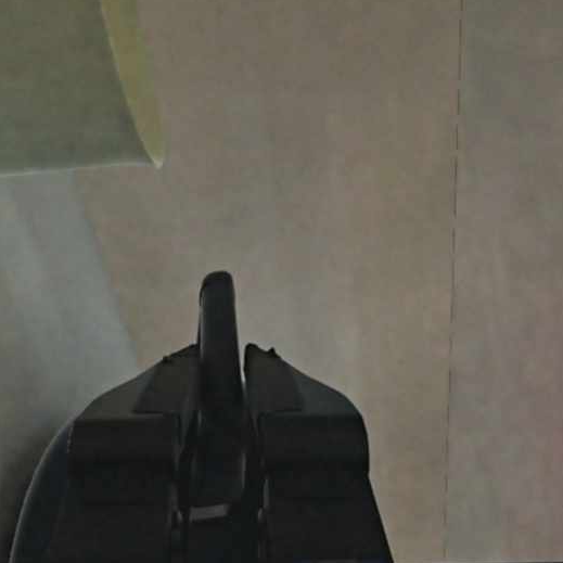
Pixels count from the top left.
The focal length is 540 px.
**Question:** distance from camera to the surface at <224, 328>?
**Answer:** 0.161 m, roughly.

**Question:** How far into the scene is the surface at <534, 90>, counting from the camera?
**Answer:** Maybe 0.310 m.

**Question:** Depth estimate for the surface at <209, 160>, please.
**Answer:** The surface at <209, 160> sits about 0.406 m away.

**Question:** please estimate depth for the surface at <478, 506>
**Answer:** About 0.495 m from the camera.

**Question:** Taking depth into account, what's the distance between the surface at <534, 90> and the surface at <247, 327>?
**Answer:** They're about 0.273 m apart.

